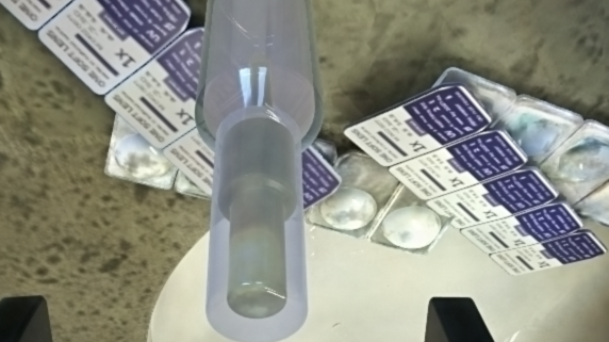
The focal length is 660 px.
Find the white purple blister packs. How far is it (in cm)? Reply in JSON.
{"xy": [480, 176], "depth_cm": 25.7}
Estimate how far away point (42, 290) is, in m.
0.333
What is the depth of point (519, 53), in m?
0.234
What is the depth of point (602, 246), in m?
0.299
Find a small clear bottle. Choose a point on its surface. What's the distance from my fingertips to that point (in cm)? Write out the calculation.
Where the fingertips would meet: at (239, 320), depth ≈ 12.4 cm
Small clear bottle: at (249, 59), depth ≈ 16.1 cm
Ahead = object depth − fingertip depth = 16.1 − 12.4 = 3.7 cm
Right of the fingertips ≈ 0.1 cm
Down from the fingertips ≈ -5.8 cm
Straight-line distance = √(ahead² + right² + down²) = √(3.7² + 0.1² + (-5.8)²) = 6.9 cm
